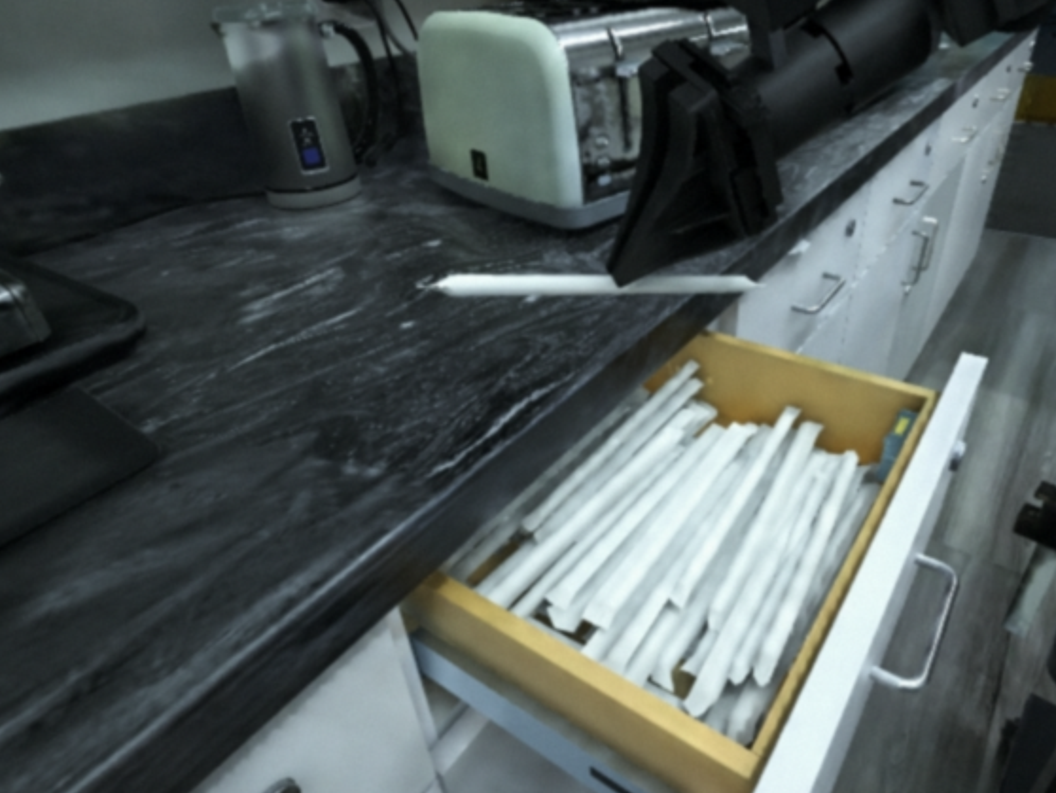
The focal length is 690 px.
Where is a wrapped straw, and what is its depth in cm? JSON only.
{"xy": [646, 286], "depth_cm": 43.4}
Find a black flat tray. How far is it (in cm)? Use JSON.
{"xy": [6, 500], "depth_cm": 35.1}
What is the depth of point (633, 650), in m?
0.405
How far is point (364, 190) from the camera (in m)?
0.783
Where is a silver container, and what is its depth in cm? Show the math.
Pixel: (298, 116)
Opposite edges: (244, 112), (376, 67)
Apparent size = sqrt((376 - 244)**2 + (112 - 67)**2) = 139 px
Real size ~ 14.4 cm
Distance from the camera = focal length * real size / apparent size = 690 * 14.4 / 139 = 71.5 cm
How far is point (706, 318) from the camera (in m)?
0.561
